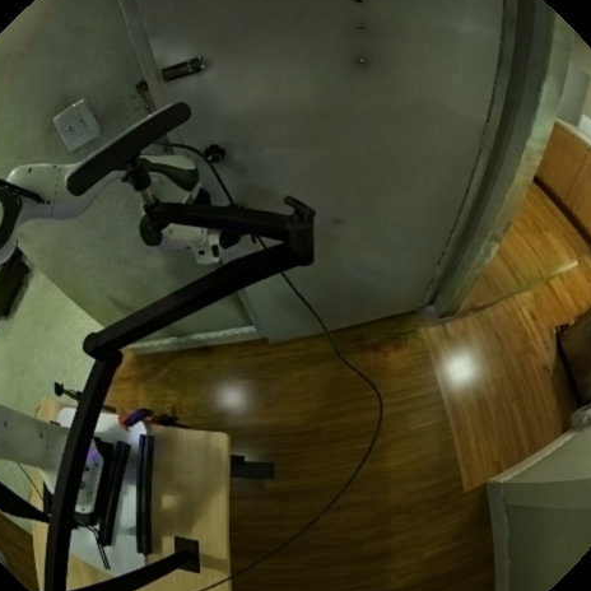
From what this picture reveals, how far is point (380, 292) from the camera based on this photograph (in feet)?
4.248

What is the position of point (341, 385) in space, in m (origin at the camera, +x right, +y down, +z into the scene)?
(0.244, 0.468, 1.344)

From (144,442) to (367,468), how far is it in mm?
1042

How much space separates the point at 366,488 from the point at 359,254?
1082mm

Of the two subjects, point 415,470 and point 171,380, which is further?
point 171,380

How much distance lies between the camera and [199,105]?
0.485 metres

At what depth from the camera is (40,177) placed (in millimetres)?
284

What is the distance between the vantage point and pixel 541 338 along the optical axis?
128.1 cm

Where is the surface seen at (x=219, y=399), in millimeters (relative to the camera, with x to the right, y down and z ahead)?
(-413, 568, 1362)

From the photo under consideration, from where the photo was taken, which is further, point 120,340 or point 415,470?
point 415,470

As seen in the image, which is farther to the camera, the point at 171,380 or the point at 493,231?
the point at 171,380

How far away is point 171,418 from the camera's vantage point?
597 mm

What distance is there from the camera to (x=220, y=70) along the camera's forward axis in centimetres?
42.9

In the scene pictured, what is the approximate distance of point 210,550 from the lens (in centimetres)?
36.5

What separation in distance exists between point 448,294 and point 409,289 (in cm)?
24.7

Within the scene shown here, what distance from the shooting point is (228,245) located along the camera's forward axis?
728 millimetres

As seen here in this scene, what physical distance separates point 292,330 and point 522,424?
4.869ft
